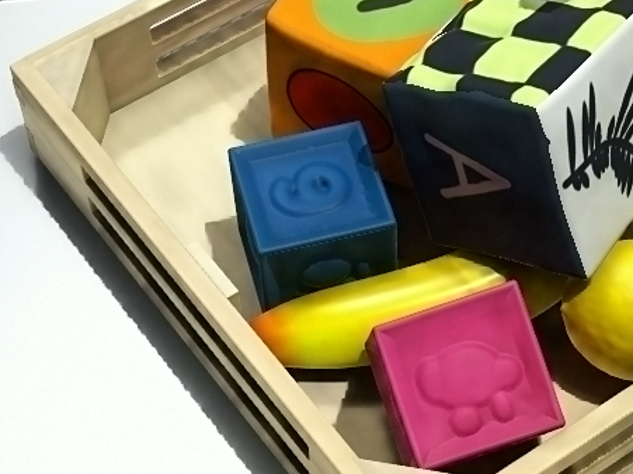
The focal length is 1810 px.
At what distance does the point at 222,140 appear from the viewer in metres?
0.783

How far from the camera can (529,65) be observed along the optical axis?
64.4cm

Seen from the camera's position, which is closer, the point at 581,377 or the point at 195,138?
the point at 581,377

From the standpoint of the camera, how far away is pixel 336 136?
714mm

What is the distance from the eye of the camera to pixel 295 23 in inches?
28.17

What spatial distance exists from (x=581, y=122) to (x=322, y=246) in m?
0.113

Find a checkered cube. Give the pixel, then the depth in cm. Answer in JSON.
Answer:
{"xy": [541, 125], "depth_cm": 62.7}

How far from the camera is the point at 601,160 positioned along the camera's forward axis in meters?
0.655

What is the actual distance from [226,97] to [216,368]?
148mm

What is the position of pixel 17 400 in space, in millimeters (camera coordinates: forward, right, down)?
(713, -118, 64)

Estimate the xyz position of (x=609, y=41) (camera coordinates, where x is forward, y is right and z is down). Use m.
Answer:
(0.649, 0.105, -0.070)

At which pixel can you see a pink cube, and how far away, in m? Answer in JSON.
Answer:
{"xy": [459, 372], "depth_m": 0.631}

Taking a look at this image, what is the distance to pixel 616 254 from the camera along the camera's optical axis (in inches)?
26.29

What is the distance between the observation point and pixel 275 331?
691mm

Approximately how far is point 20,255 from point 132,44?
10.3 centimetres

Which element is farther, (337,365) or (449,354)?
(337,365)

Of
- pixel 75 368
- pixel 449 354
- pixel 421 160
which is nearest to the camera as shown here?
pixel 449 354

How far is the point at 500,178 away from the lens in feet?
2.138

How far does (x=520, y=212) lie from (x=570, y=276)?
0.039 m
